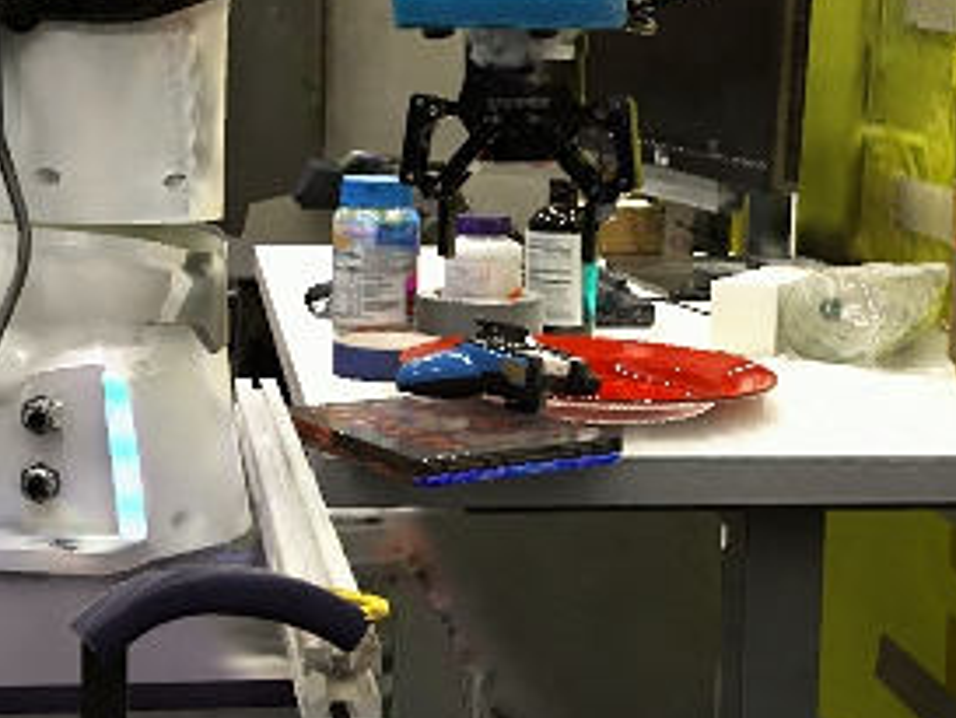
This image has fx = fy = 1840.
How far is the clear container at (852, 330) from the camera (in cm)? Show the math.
Actual size ≈ 8.1 cm
Edges: (864, 266), (864, 367)
Size in the image = 367 − 266 = 101 px
Distance from the camera = focal length × actual size / size in the image = 1840 × 8.1 / 101 = 147.6 cm
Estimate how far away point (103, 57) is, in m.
0.772
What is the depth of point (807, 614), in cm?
116.1
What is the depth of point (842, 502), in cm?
111.5
